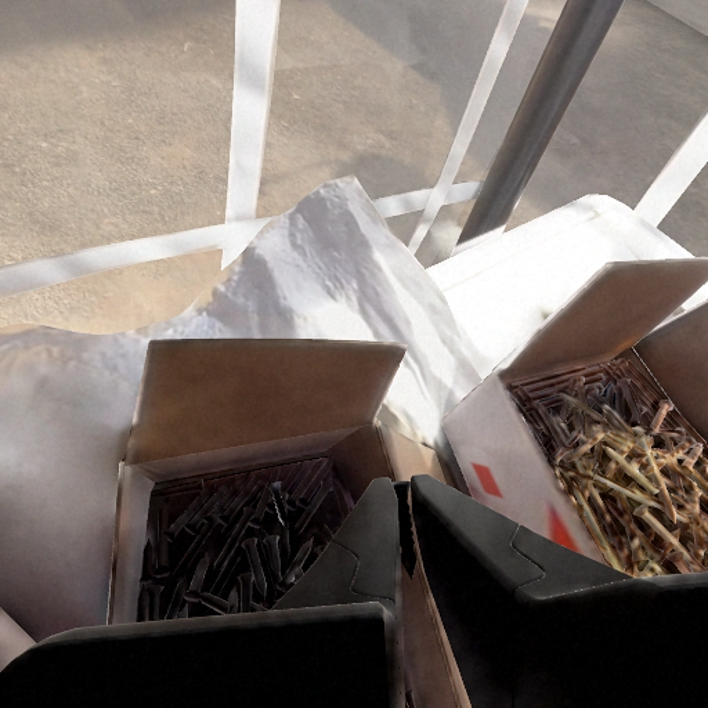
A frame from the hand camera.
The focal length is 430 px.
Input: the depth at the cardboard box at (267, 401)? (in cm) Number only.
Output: 12.3
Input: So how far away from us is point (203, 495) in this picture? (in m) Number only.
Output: 0.154
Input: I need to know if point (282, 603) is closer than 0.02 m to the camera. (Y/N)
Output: N
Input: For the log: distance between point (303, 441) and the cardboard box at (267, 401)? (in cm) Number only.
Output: 3.9
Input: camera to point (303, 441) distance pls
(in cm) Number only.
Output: 15.7
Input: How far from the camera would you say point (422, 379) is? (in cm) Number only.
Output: 22.3
